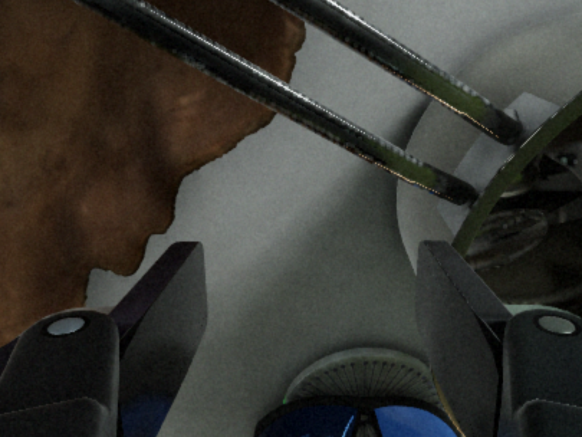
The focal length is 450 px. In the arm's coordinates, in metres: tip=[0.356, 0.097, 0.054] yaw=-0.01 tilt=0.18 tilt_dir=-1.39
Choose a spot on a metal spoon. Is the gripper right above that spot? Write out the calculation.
Metal spoon: pixel (574, 145)
Going straight down, the gripper lands at: (303, 137)
Error right in the image ≈ 0.106 m
Error up in the image ≈ 0.007 m
Image right, in the arm's axes = (cos(yaw), sin(yaw)) = (cos(-0.01), sin(-0.01)) = (1.000, -0.010)
Image up, in the arm's axes = (-sin(yaw), cos(yaw)) = (0.010, 1.000)
Move = error right × image right + error up × image up = 0.106 × (1.000, -0.010) + 0.007 × (0.010, 1.000) = (0.106, 0.006) m
New position = tip + move = (0.356, 0.097) + (0.106, 0.006) = (0.462, 0.103) m
Length of the move = √(0.106² + 0.006²) = 0.106 m
Lined up (within 0.02 m)? 0.106 ≥ 0.02, so no
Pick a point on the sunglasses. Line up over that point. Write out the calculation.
Sunglasses: pixel (299, 423)
Going straight down, the gripper lands at: (303, 137)
Error right in the image ≈ -0.004 m
Error up in the image ≈ -0.166 m
Image right, in the arm's axes = (cos(yaw), sin(yaw)) = (cos(-0.01), sin(-0.01)) = (1.000, -0.010)
Image up, in the arm's axes = (-sin(yaw), cos(yaw)) = (0.010, 1.000)
Move = error right × image right + error up × image up = -0.004 × (1.000, -0.010) + (-0.166) × (0.010, 1.000) = (-0.006, -0.166) m
New position = tip + move = (0.356, 0.097) + (-0.006, -0.166) = (0.350, -0.069) m
Length of the move = √((-0.006)² + (-0.166)²) = 0.166 m
Lined up before the move (within 0.02 m)? 0.166 ≥ 0.02, so no
